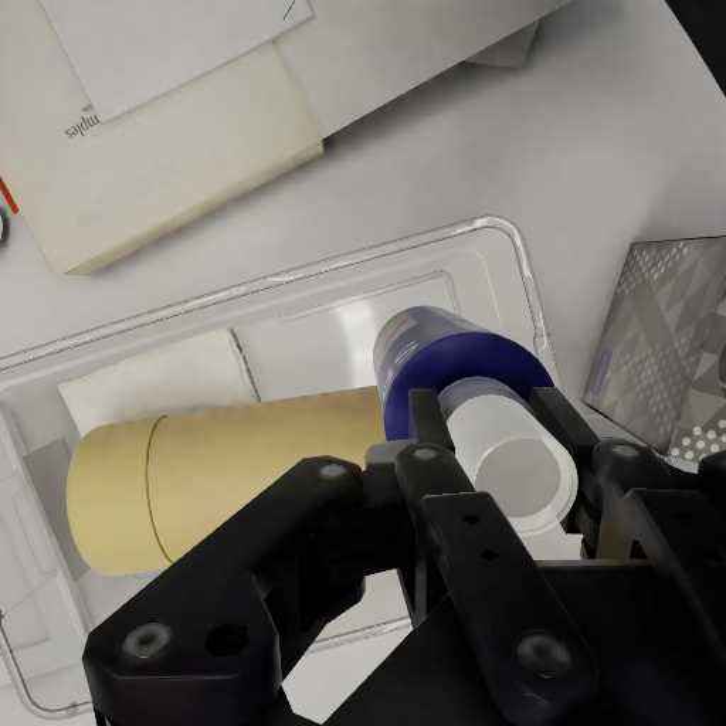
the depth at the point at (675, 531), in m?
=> Approximately 0.090 m
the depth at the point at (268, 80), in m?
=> Approximately 0.368 m
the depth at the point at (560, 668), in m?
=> Approximately 0.066 m
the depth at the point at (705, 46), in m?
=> Approximately 1.084 m
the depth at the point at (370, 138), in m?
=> Approximately 0.414 m
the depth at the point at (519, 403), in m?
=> Approximately 0.157 m
